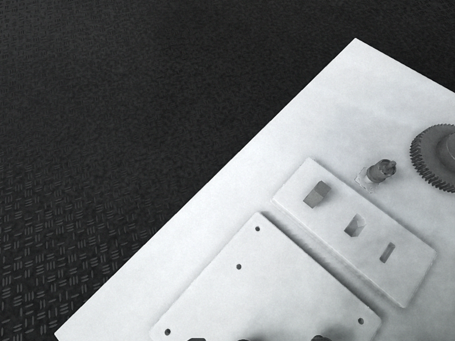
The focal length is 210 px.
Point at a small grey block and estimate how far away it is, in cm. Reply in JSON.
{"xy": [323, 188], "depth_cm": 15.1}
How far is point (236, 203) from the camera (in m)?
0.173
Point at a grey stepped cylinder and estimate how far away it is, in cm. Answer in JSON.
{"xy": [381, 169], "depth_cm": 15.5}
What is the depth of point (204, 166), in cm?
19.2
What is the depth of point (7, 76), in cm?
22.6
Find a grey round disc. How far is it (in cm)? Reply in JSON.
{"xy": [446, 143], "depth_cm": 16.8}
